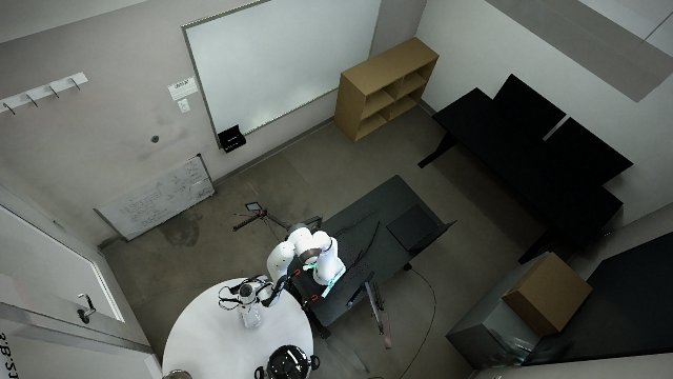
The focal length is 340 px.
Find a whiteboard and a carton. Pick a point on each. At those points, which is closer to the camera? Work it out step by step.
Whiteboard: pixel (158, 205), depth ≈ 306.9 cm
Carton: pixel (544, 286), depth ≈ 235.3 cm
Depths: 235.3 < 306.9
Closer to the camera: carton
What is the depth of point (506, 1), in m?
0.703
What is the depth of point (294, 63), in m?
2.935
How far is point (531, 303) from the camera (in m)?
2.283
